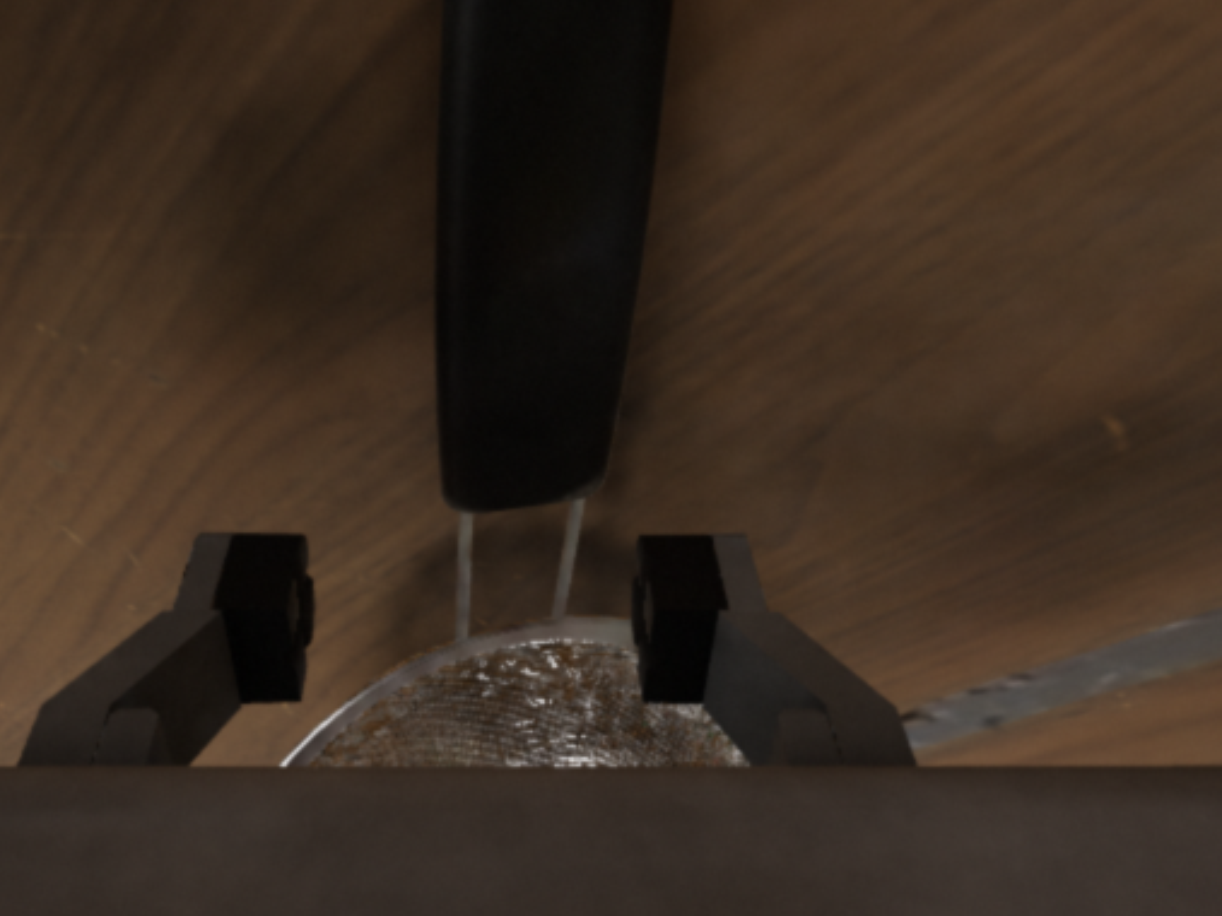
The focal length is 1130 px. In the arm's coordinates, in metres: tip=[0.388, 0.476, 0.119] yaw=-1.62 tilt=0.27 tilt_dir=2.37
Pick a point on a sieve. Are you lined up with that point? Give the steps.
Sieve: pixel (557, 244)
Going straight down, the gripper lands at: (508, 410)
Gap right in the image ≈ 0.006 m
Gap up in the image ≈ 0.028 m
Image right, in the arm's axes = (cos(yaw), sin(yaw)) = (cos(-1.62), sin(-1.62)) = (-0.049, -0.999)
Image up, in the arm's axes = (-sin(yaw), cos(yaw)) = (0.999, -0.049)
Move = gap right · image right + gap up · image up = 0.006 · (-0.049, -0.999) + 0.028 · (0.999, -0.049) = (0.028, -0.007) m
Target = tip + move = (0.388, 0.476) + (0.028, -0.007) = (0.416, 0.469) m
Length of the move = √(0.028² + (-0.007)²) = 0.029 m
Lined up (within 0.02 m)? 0.029 ≥ 0.02, so no
